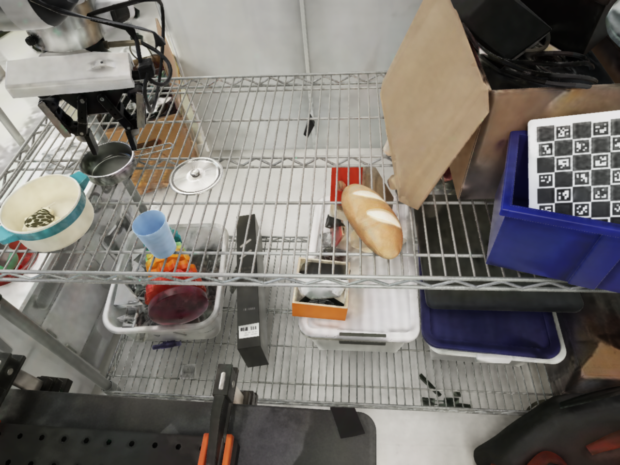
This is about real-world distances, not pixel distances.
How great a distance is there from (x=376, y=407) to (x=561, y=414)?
0.406m

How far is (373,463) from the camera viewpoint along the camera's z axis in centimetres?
42.8

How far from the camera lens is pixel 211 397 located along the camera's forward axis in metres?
1.099

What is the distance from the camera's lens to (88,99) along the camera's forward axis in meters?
0.590

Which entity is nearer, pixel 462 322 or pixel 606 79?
pixel 606 79

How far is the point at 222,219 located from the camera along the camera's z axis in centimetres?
167.0

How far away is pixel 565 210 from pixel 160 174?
154.5cm

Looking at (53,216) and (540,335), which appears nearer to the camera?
(53,216)

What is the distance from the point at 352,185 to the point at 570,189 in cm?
29.2

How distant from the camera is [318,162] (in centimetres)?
183.0

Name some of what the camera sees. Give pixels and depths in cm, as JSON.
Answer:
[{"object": "cream pot", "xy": [48, 189], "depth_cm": 72.5}, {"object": "brown bread loaf", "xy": [384, 231], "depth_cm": 59.4}]

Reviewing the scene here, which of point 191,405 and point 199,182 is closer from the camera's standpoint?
point 191,405

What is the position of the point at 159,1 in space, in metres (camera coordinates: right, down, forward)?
(-0.197, -0.302, 0.554)

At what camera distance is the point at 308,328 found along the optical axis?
3.302 feet

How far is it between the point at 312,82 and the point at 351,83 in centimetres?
9.2

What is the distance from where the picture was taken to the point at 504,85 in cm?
58.1

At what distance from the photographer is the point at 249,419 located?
46.5 centimetres

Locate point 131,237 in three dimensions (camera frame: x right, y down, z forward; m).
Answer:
(-0.539, 0.015, 1.285)
